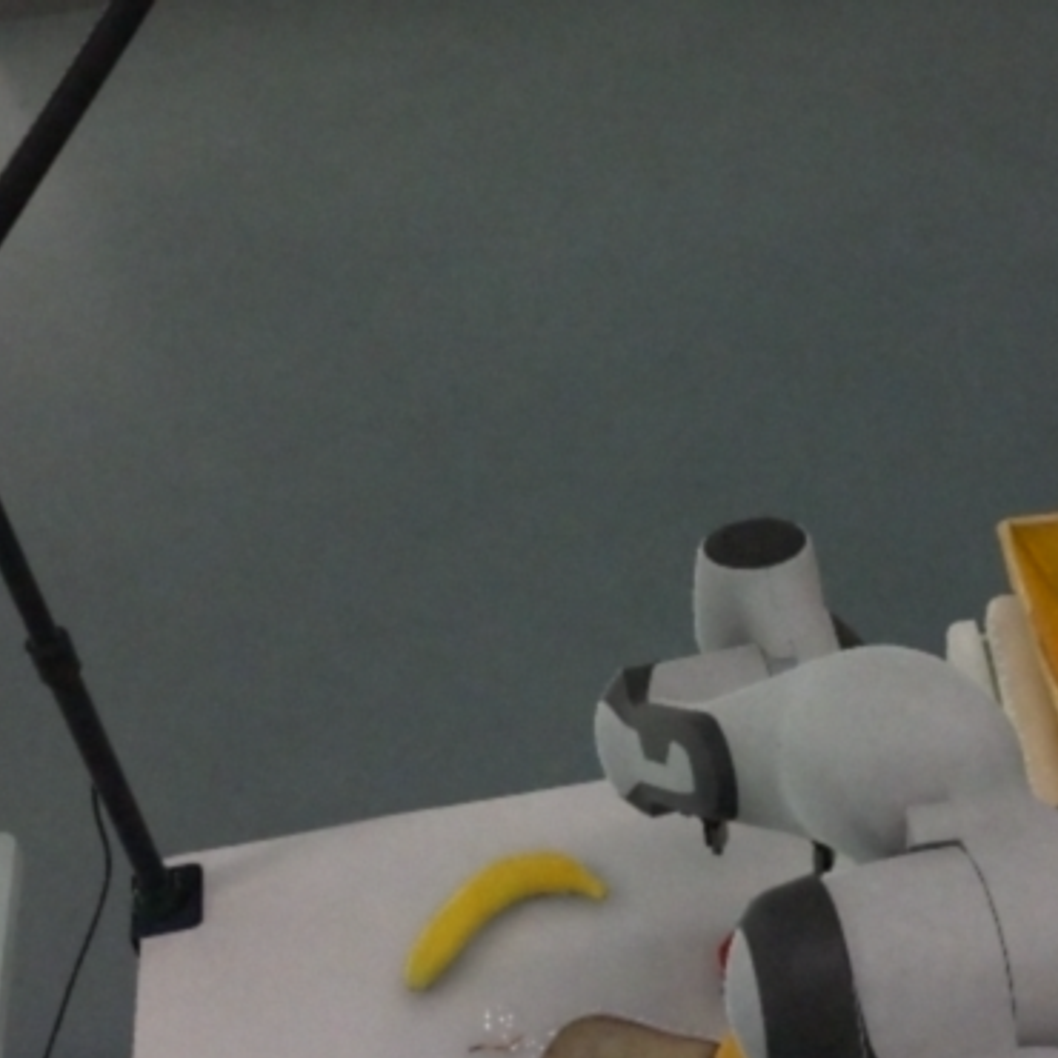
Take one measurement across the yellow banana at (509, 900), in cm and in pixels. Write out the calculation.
Actual span ≈ 16.5 cm
Opposite edges: (414, 947), (581, 866)
Span in pixels = √((581 − 414)² + (947 − 866)²) = 186 px
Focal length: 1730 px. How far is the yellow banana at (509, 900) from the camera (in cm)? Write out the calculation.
Distance = focal length × actual span ÷ span in pixels = 1730 × 16.5 ÷ 186 = 153.5 cm
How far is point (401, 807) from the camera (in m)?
2.646
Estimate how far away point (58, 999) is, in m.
2.444
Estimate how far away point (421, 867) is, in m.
1.605
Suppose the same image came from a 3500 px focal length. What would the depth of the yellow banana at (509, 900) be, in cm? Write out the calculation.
Distance = focal length × actual span ÷ span in pixels = 3500 × 16.5 ÷ 186 = 310.5 cm
